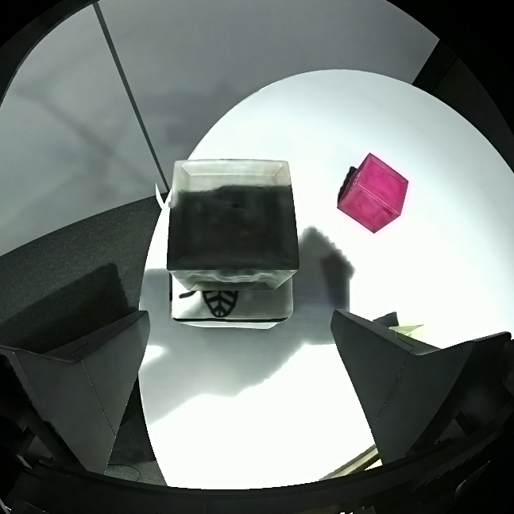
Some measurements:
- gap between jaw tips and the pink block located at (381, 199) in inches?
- 7.4 in
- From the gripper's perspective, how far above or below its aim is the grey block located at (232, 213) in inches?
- 1.9 in up
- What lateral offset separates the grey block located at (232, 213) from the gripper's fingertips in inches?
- 0.2 in to the left
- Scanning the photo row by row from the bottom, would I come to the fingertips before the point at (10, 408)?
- no
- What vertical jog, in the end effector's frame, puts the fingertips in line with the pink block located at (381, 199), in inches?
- 2.5 in up
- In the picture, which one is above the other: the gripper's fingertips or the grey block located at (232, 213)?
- the grey block located at (232, 213)
